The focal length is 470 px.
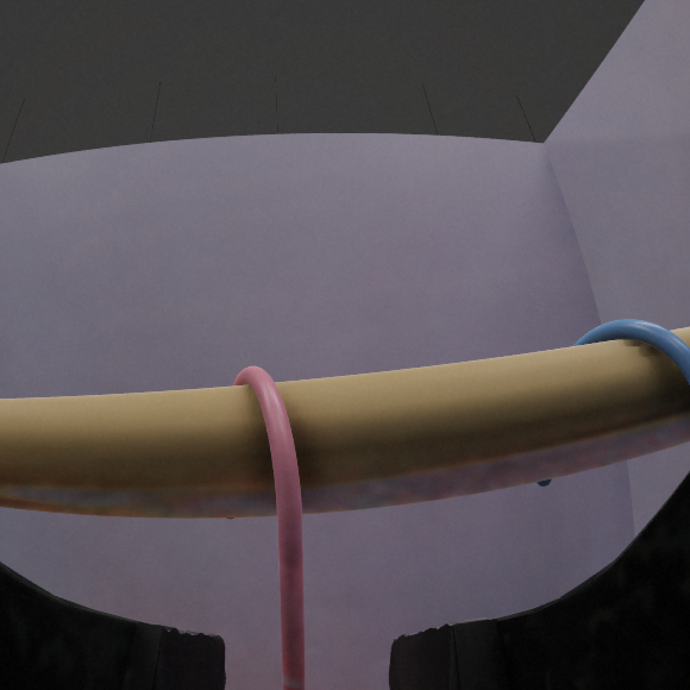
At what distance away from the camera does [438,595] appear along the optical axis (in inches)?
15.10

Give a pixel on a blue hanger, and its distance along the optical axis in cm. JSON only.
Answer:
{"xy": [665, 336], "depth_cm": 9.0}

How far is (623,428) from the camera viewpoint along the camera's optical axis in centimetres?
9.1

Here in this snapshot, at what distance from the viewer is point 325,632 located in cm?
36.3

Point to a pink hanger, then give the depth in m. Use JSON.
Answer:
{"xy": [262, 383], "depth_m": 0.092}

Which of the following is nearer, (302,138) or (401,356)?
(401,356)

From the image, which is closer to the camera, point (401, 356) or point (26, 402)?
point (26, 402)

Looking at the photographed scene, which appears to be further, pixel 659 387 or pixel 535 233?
pixel 535 233

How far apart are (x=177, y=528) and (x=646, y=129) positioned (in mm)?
573

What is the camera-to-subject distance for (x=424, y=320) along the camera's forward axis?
1.490 feet

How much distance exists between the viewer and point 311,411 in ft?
0.307

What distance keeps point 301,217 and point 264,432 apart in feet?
1.334

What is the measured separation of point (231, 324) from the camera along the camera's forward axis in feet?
1.409

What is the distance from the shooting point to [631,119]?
0.381 meters

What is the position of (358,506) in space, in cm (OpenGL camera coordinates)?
(0.3, -3.4, -9.6)

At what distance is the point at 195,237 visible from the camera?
44.9 centimetres

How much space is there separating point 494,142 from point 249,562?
53.9 cm

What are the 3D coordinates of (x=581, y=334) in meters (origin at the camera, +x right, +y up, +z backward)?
(0.258, 0.007, -0.473)

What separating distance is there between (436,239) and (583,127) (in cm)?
23.0
